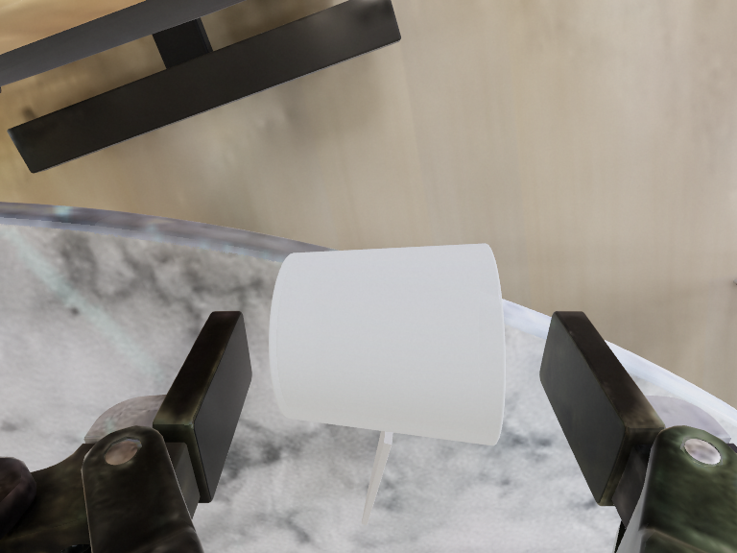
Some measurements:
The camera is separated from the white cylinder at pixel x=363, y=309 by 10.3cm.
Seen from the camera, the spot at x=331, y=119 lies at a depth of 81.1cm.
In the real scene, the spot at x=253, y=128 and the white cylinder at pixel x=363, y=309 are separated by 78.3cm, point to point.
